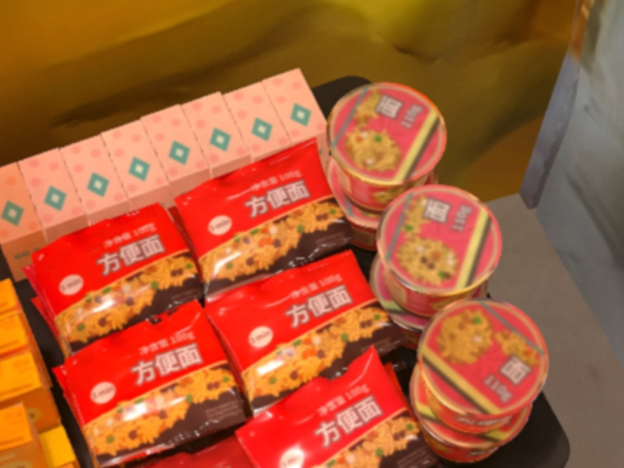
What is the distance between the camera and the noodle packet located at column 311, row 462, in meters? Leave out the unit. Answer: 1.43
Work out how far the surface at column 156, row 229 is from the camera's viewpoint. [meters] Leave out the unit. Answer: 1.56
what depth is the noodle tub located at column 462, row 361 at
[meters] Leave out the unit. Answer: 1.42
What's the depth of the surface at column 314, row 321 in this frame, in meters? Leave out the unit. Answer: 1.51
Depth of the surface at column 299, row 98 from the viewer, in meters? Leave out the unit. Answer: 1.70
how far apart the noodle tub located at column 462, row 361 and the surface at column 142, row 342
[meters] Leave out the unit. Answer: 0.35
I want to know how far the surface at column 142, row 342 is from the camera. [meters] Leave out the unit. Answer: 1.50
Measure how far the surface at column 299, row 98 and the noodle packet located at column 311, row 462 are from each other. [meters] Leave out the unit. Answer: 0.49
